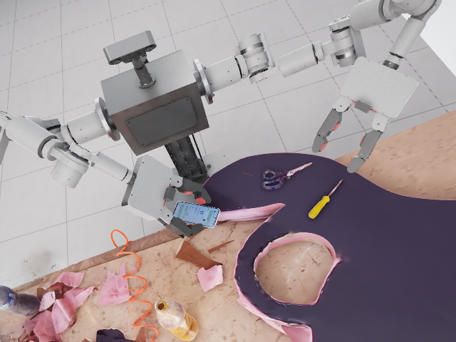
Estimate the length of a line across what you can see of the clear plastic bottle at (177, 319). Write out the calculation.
Real size ≈ 6.8 cm
Endpoints: (168, 329), (185, 312)
Size in pixels = √((185 - 168)² + (329 - 312)²) = 24 px
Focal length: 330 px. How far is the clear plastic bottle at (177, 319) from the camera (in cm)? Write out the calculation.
Distance = focal length × real size / size in pixels = 330 × 6.8 / 24 = 93.5 cm
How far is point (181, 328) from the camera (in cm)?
98.1
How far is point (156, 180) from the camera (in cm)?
99.9
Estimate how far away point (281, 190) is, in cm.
119.7
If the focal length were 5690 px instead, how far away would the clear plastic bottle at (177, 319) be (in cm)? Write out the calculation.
Distance = focal length × real size / size in pixels = 5690 × 6.8 / 24 = 1612.2 cm
